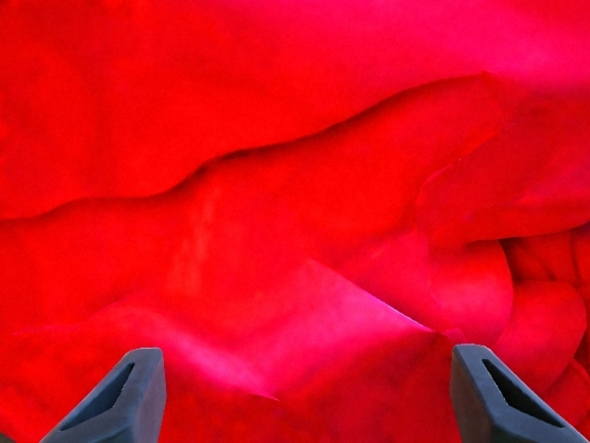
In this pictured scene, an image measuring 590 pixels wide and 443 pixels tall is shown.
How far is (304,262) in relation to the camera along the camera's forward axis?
132 millimetres

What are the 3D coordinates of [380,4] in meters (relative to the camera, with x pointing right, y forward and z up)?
(0.015, 0.131, 0.037)

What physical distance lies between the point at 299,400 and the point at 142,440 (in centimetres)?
3.0

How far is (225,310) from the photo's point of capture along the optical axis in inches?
5.16

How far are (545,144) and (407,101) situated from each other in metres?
0.028

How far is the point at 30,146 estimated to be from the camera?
145 millimetres

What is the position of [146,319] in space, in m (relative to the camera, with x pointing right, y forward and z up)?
(-0.026, 0.132, -0.017)

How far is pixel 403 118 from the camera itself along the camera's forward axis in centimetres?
13.1

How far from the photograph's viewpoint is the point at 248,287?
0.132 metres

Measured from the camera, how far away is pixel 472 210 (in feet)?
0.453

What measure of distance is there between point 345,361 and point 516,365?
0.130 feet

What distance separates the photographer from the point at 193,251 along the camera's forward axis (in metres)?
0.137

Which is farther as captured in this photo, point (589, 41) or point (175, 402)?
point (589, 41)

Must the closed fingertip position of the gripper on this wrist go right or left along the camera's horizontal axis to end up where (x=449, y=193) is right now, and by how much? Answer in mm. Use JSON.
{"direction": "right", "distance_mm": 24}

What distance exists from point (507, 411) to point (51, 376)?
0.308 feet

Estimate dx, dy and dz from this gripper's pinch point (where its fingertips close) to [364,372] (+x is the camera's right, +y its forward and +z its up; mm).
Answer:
(8, 11, -5)

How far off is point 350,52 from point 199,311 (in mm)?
51

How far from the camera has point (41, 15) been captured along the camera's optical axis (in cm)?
13.7

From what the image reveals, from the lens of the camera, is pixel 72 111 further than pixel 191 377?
Yes

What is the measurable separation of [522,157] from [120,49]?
74mm

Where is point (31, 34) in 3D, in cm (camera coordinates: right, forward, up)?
(-4.8, 13.9, 3.4)

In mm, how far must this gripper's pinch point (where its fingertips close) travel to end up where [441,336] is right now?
29

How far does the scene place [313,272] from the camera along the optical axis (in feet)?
0.426

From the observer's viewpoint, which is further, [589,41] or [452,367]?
[589,41]
